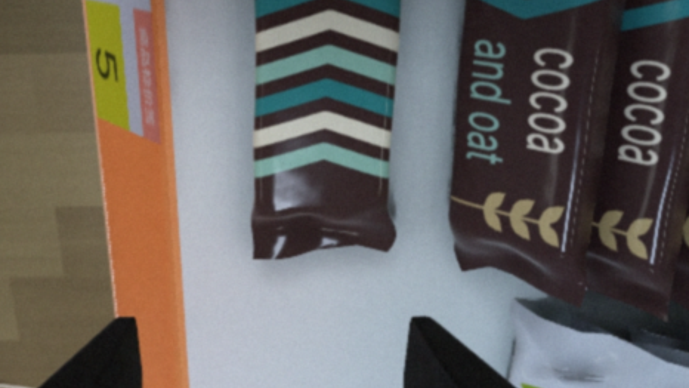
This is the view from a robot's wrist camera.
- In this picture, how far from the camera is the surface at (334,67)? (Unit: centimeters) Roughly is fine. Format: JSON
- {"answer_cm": 17}
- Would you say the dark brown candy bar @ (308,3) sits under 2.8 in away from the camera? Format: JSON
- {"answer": false}
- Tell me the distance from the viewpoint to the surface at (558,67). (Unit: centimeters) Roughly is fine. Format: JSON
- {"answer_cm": 17}
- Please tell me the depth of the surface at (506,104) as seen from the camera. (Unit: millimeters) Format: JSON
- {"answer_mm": 180}
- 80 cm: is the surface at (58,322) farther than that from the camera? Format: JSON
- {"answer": true}
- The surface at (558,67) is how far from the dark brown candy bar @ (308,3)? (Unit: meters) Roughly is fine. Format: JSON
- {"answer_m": 0.06}
